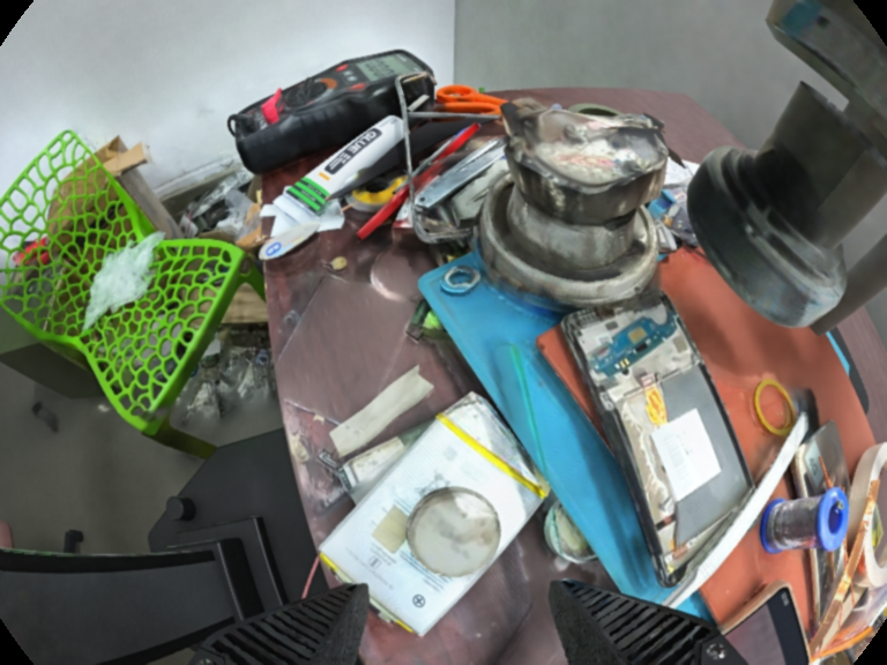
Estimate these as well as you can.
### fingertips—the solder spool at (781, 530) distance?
164 millimeters.

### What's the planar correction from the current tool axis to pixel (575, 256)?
Right by 61 millimeters / up by 119 millimeters.

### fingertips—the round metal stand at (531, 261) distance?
152 millimeters.

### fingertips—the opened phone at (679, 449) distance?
116 millimeters.

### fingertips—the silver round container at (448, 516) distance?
40 millimeters.

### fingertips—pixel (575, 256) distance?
152 millimeters.

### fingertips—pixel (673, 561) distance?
100 millimeters.

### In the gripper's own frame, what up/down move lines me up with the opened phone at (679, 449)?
Up by 27 millimeters.

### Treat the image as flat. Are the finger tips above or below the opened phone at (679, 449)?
Below.

